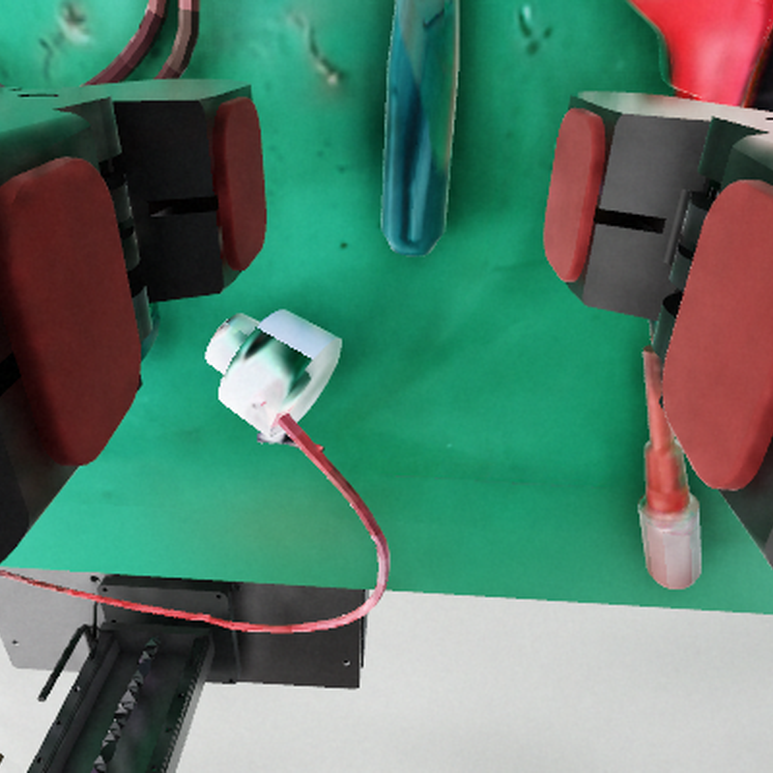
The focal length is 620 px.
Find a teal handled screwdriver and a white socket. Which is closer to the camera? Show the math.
Teal handled screwdriver: pixel (426, 68), depth ~ 15.0 cm
White socket: pixel (248, 352), depth ~ 17.3 cm
Compare the depths: 15.0 < 17.3
Closer: teal handled screwdriver
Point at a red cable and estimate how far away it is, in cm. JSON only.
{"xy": [296, 435], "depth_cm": 17.9}
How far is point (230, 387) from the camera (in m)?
0.177
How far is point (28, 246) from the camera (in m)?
0.062
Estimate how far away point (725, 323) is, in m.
0.074
